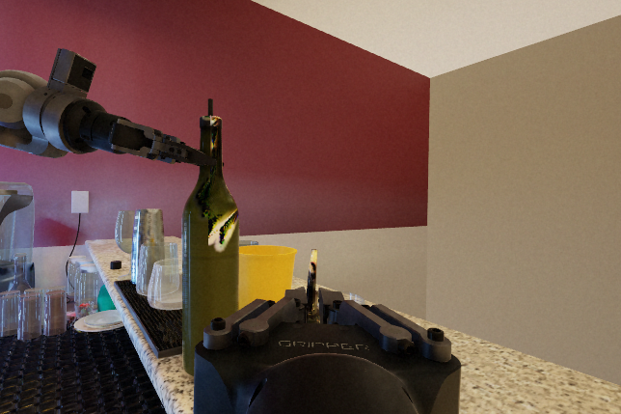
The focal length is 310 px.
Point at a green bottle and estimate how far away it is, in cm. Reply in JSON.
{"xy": [210, 206], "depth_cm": 36.1}
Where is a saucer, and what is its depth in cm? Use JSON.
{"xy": [113, 316], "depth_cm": 122.7}
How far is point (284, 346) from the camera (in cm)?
11.4
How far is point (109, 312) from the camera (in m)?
1.25
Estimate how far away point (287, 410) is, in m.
0.07
